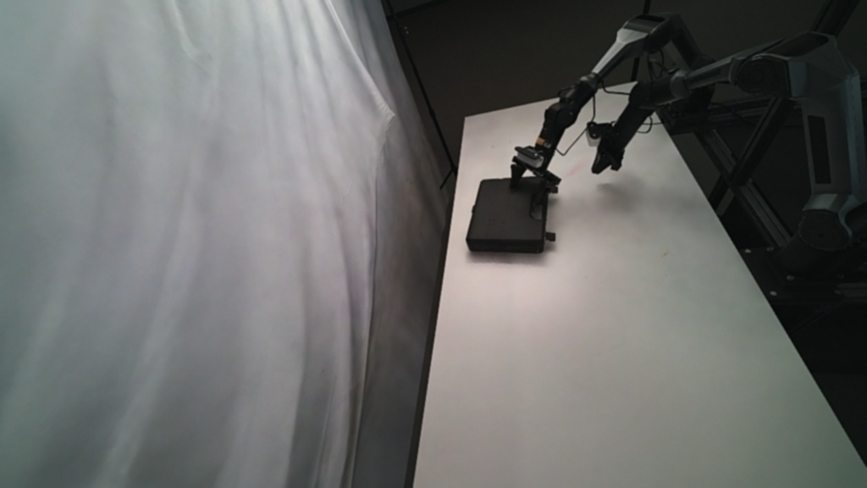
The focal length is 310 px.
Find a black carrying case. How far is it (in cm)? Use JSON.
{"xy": [516, 225], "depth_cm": 84.7}
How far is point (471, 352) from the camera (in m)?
0.721
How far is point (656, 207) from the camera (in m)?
0.823
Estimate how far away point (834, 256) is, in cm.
53.0
